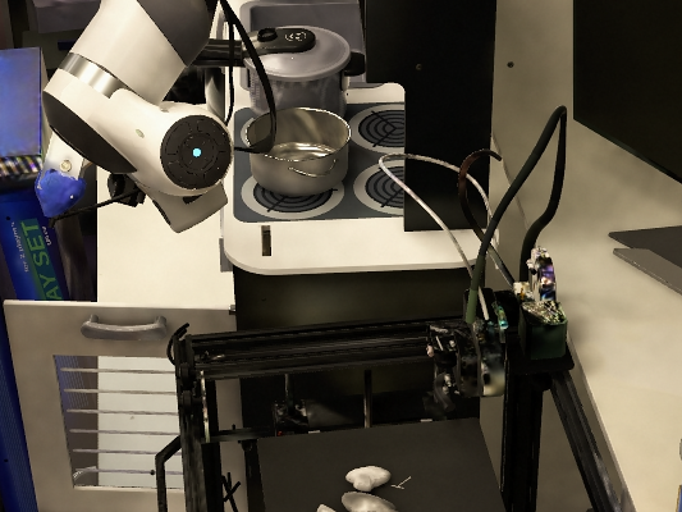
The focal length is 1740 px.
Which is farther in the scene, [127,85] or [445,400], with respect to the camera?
[445,400]

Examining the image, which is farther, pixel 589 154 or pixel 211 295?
pixel 211 295

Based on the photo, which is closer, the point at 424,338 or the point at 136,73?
the point at 136,73

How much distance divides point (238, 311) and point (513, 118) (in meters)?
0.48

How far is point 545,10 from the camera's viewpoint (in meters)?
2.46

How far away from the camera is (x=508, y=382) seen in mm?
1899

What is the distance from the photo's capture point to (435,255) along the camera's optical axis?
1.88 m

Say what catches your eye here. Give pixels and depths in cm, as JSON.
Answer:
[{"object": "silver metal pot", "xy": [300, 137], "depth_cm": 205.9}, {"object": "grey cookware", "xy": [275, 49], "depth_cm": 206.4}, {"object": "black open-frame printer", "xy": [293, 461], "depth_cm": 174.4}]

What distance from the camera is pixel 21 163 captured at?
2.81 metres

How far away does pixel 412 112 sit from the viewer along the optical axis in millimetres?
1834

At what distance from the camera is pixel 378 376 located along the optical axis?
2034 mm

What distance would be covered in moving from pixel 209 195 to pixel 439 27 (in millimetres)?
292

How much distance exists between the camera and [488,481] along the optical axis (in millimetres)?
1714

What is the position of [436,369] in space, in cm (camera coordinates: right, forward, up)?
(10.2, 185.8, -12.1)

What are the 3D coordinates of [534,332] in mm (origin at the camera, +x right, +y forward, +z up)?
(193, 1736, -76)

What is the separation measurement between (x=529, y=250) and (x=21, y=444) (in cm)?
150.2

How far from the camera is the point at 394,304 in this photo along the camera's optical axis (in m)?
1.98

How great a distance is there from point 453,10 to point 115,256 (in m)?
1.18
